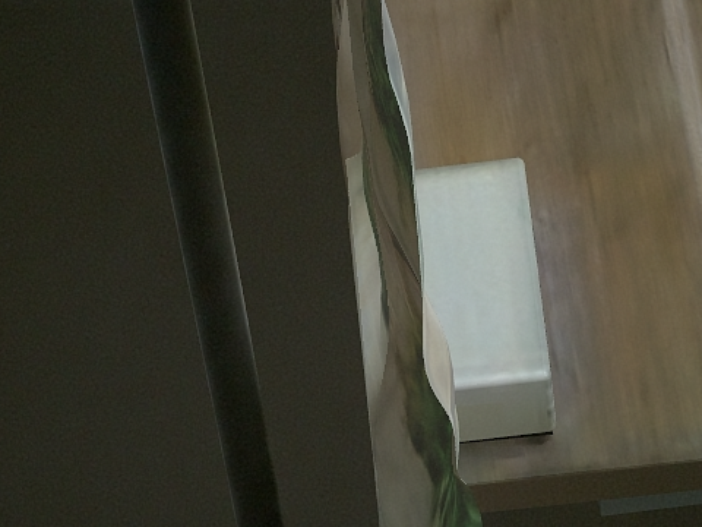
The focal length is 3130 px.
Between pixel x=499, y=492 and pixel x=85, y=95, what's closest to the camera?
=> pixel x=499, y=492
what depth is pixel x=296, y=278 at
I need it in cm.
=> 270
Looking at this photo, what's the depth of pixel x=214, y=62? I need it in cm.
=> 287
What is the direct line distance between pixel x=214, y=62 and pixel x=635, y=160? I need it in cm.
=> 132
Distance from camera: which is greater, pixel x=546, y=306 or pixel x=255, y=315?
=> pixel x=255, y=315
Does pixel x=635, y=160 sit beyond the 360 cm mark from the camera?
=> no
